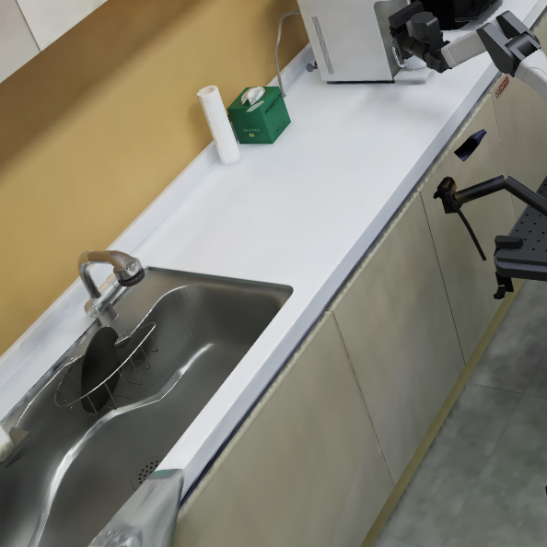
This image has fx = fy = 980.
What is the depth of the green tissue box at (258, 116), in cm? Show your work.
Actual span: about 16.1 cm
Endpoints: (249, 87), (268, 143)
Apparent span = sqrt((268 - 249)^2 + (143 - 87)^2) = 59 px
Depth = focal length * actual span / apparent span = 980 * 16.1 / 59 = 267.4 cm
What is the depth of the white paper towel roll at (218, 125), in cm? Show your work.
Actual span: about 22.3 cm
Endpoints: (205, 86), (232, 164)
Apparent span = sqrt((232 - 205)^2 + (164 - 86)^2) = 83 px
Depth = focal length * actual span / apparent span = 980 * 22.3 / 83 = 263.3 cm
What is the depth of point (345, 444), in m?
2.335
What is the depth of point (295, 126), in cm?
277.6
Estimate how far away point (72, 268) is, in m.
2.397
